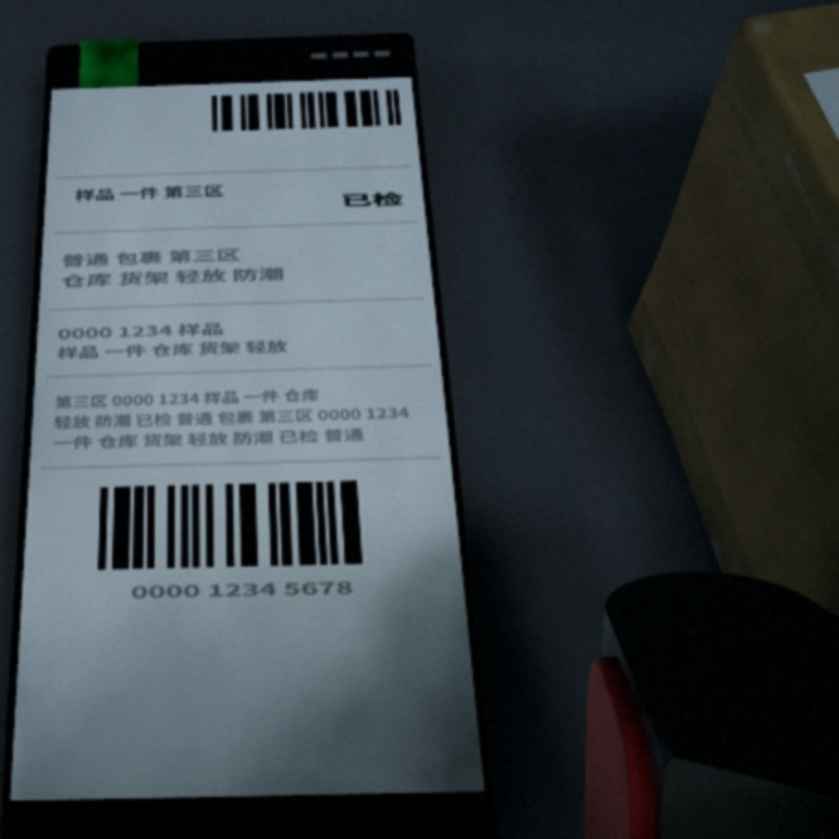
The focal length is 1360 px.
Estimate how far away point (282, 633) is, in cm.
22.6
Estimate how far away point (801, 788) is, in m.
0.126
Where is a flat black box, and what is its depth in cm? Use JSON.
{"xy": [238, 225], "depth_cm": 26.5}
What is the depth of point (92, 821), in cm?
21.3
